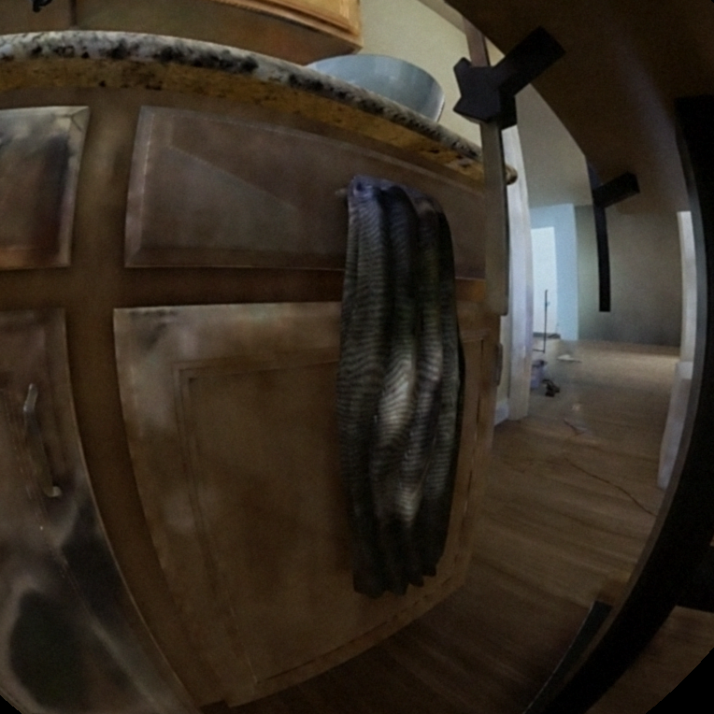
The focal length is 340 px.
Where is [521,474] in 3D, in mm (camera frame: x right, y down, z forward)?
(664, 483, 1235)

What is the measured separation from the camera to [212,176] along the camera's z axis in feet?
0.733

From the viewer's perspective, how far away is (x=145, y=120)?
0.183 m

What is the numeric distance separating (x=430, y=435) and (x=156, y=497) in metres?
0.237

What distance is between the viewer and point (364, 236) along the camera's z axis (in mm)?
267

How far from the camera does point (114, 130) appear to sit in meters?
0.186

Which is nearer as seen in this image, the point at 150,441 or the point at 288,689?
the point at 150,441

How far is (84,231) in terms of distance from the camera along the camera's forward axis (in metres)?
0.192

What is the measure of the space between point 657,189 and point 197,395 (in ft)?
1.905

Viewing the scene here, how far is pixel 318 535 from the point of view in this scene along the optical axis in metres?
0.345

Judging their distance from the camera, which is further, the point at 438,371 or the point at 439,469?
the point at 439,469

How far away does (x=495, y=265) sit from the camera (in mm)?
175

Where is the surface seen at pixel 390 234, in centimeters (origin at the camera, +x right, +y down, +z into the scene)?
(2.9, -10.2, 27.4)

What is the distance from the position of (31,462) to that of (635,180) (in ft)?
2.067

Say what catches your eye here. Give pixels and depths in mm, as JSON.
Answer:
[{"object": "cabinet door", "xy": [29, 525], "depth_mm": 160}, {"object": "grey towel", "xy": [396, 342], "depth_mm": 278}]

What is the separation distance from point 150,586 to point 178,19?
108.9 cm

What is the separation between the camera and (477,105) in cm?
15.3

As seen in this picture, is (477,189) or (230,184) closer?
(230,184)
